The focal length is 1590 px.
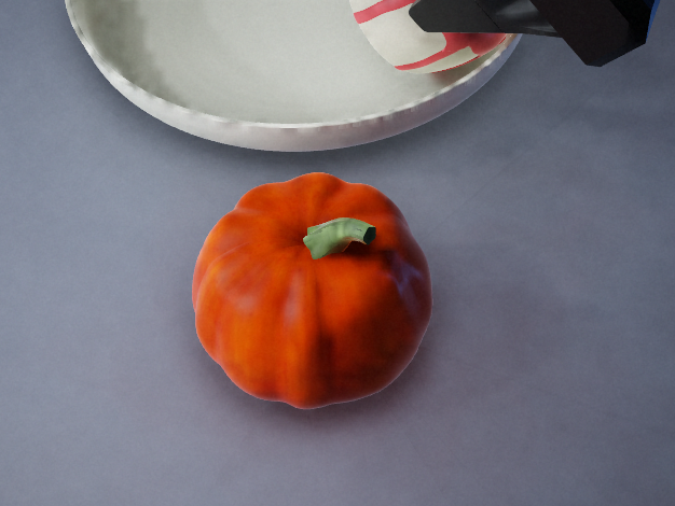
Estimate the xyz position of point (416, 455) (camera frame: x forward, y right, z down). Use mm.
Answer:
(522, 26, 67)

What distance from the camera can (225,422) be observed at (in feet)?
1.750

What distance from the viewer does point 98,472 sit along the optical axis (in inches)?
20.57

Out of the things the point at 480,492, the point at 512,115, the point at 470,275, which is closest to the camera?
the point at 480,492

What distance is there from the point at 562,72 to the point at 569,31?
14.1 centimetres

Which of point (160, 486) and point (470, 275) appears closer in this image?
point (160, 486)

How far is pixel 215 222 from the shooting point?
59.3 cm

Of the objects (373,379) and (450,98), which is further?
(450,98)

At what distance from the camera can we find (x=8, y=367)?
55.2 centimetres

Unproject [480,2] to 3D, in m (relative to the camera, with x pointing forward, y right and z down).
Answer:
(0.549, 0.049, -0.087)

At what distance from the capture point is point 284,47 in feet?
2.133

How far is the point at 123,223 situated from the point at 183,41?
0.099 m

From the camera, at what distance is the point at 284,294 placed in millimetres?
498

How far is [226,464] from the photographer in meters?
0.523

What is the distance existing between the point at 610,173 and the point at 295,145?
12.0cm

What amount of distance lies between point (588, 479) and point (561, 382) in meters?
0.039

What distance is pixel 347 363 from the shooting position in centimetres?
50.3
